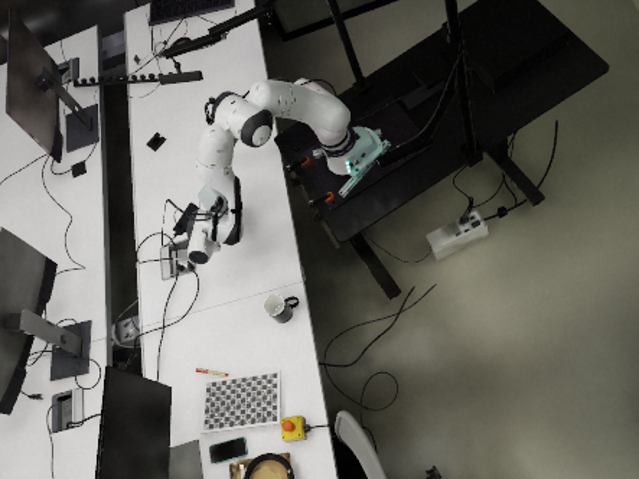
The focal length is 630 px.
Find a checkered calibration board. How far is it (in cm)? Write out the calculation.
Location: (248, 400)
Edges: (237, 375), (244, 428)
Apparent span = sqrt((244 - 237)^2 + (428 - 375)^2) = 53 px
True span ≈ 19.9 cm
Distance from the camera = focal length * true span / apparent span = 630 * 19.9 / 53 = 236.5 cm
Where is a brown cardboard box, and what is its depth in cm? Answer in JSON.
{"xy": [269, 476], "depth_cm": 209.4}
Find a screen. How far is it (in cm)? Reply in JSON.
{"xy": [23, 84], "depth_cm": 256.4}
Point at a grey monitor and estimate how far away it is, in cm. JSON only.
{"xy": [5, 302], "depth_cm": 221.2}
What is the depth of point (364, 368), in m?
2.958
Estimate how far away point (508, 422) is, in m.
2.697
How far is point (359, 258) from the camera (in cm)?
317.6
